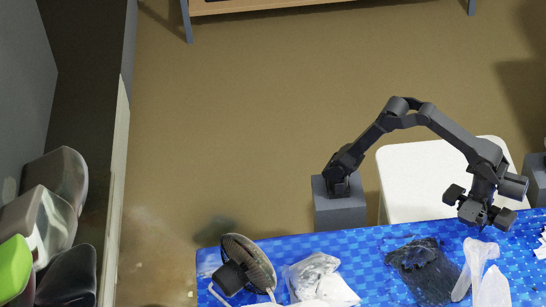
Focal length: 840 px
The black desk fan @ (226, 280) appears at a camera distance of 2.03 m.
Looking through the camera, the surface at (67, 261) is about 2.44 m away.
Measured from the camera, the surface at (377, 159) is 2.50 m away.
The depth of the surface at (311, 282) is 2.12 m.
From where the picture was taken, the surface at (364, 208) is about 2.34 m away.
